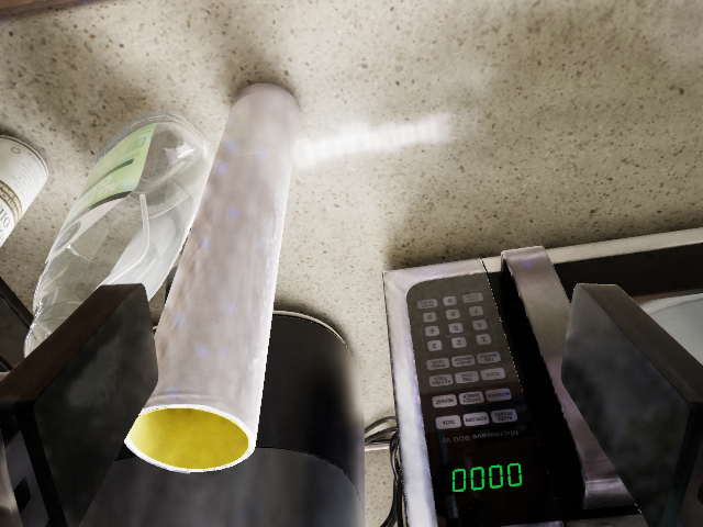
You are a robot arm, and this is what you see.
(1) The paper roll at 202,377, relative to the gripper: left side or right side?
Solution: Left.
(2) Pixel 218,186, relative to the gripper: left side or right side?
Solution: Left.
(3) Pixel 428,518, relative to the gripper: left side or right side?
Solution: Right.
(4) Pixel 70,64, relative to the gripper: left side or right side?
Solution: Left.
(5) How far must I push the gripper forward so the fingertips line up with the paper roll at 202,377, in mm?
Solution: 66 mm.
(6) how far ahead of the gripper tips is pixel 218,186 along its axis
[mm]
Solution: 190 mm.
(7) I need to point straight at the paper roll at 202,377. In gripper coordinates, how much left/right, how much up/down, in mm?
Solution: Left by 56 mm; down by 61 mm.
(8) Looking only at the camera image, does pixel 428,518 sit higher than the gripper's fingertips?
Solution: No.
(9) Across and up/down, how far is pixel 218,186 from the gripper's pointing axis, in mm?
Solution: Left by 75 mm; down by 19 mm.
